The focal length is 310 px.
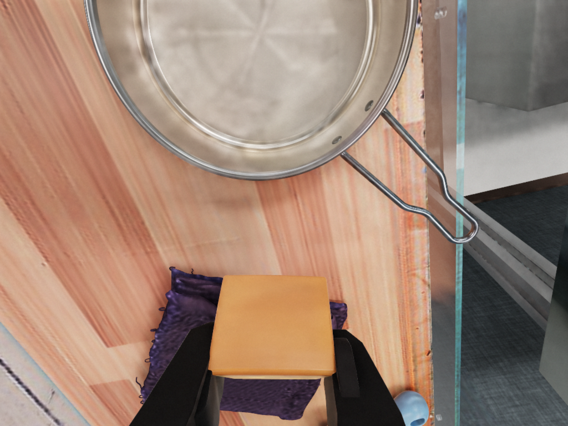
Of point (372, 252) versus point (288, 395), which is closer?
point (372, 252)

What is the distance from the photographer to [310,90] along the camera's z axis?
128 millimetres

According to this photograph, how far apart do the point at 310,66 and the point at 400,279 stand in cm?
12.2

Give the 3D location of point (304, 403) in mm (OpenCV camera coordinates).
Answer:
(13, 125, 203)

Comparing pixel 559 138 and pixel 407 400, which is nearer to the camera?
pixel 407 400

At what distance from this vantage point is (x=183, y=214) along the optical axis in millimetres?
154

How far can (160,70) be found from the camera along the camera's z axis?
4.88 inches

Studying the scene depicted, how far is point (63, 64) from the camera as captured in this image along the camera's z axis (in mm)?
123

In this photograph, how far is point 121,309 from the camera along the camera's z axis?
18.2 centimetres

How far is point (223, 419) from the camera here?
232mm

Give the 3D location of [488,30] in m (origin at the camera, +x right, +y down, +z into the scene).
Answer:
(0.247, -0.220, 0.374)

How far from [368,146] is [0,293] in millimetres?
215

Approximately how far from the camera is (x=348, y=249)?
0.543 ft

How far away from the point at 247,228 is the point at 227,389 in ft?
0.365

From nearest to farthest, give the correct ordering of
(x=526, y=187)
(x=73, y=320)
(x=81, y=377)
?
(x=73, y=320), (x=81, y=377), (x=526, y=187)

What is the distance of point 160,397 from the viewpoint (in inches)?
3.16
